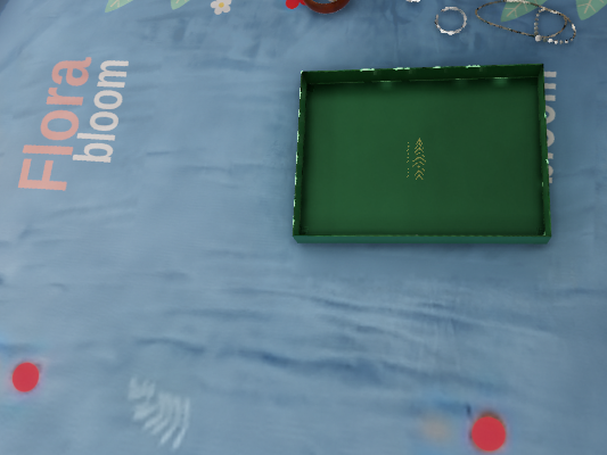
Measured in 3D, the distance from the green box tray at 443,180 to the amber bangle at 318,8 is 11.6 inches.
From the viewpoint of this photo, the green box tray at 443,180 is 33.8 inches away.
From the lens, the amber bangle at 318,8 is about 36.9 inches away.
The point at 484,241 is at a depth of 32.4 inches.
From the lens, the point at 377,212 is about 33.9 inches away.
